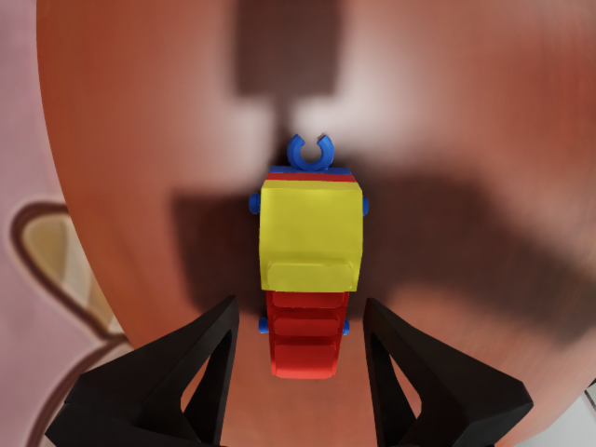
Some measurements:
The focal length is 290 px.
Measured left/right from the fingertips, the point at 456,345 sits 10.5cm right.
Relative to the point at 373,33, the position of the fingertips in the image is lower.
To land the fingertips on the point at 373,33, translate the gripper 2.7cm right, 10.9cm up and 1.9cm forward.
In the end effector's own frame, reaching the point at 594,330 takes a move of 31.8cm right, 9.5cm down and 2.3cm forward.
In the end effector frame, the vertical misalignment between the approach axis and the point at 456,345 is 6.0cm down.
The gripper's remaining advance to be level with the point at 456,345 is 2.2cm.
